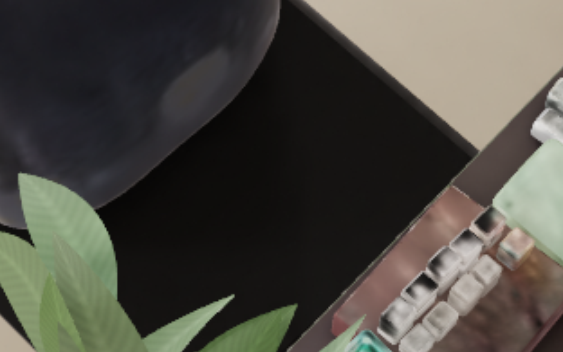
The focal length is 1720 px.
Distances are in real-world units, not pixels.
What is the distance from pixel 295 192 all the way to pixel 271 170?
3.4 cm

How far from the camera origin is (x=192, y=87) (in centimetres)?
166.3

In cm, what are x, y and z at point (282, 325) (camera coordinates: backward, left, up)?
(-99.3, -0.1, -8.7)

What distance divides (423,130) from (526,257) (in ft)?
1.326

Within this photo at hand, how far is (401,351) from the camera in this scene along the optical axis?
4.509 feet

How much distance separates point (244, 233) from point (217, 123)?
0.129 meters

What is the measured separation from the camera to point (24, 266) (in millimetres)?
1158

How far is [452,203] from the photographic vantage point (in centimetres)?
144.0

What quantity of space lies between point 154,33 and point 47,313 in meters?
0.652

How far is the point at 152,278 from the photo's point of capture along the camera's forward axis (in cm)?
171.2

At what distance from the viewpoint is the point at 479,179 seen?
4.901ft

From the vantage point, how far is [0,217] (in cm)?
165.7

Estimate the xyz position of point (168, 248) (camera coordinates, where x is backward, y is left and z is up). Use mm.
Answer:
(-1727, 113, -73)

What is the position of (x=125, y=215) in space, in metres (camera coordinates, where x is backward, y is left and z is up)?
(-1.742, 0.158, -0.040)

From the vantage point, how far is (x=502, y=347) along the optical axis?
1383mm

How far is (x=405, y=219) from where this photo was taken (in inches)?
68.79
